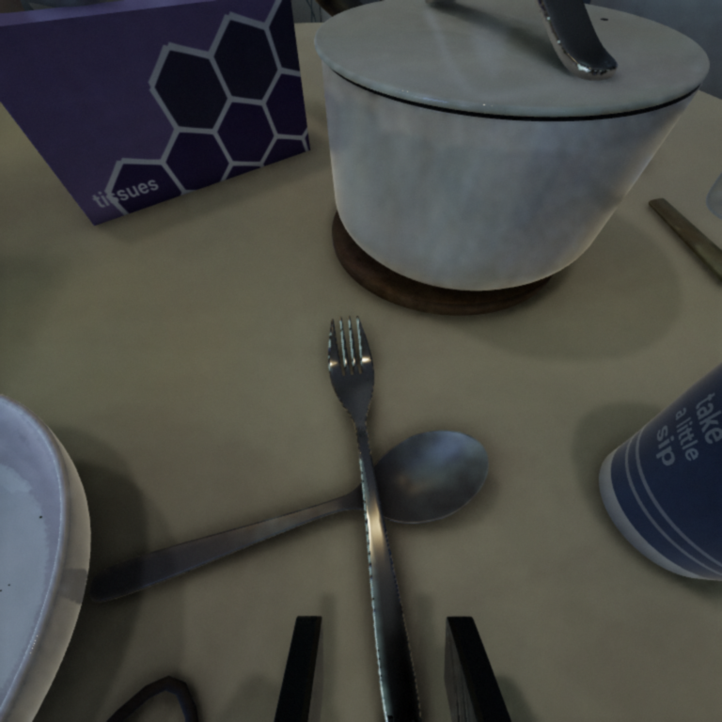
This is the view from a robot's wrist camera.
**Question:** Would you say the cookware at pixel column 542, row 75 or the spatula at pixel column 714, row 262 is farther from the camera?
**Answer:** The spatula

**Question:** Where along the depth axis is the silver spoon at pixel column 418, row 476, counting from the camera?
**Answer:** 17.2 cm

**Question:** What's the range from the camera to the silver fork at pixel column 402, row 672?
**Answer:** 12.9 cm

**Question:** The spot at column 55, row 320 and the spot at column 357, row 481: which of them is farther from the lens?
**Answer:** The spot at column 55, row 320

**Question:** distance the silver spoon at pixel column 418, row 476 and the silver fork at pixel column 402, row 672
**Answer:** 7.5 cm

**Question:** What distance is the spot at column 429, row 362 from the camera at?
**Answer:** 21.6 cm

